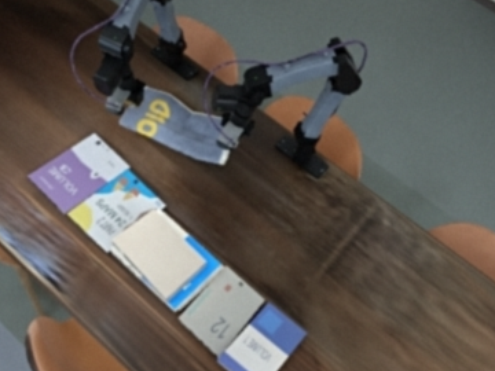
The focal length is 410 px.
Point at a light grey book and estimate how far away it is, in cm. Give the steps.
Location: (222, 320)
Edges: (198, 338), (247, 283)
Span in the image = sqrt((247 - 198)^2 + (338 - 283)^2) = 74 px
True span: about 21.5 cm
Distance from the camera = focal length * true span / span in the image = 410 * 21.5 / 74 = 119.1 cm
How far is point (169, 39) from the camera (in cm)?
141.7
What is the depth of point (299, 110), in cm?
157.4
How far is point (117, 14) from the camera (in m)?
1.096
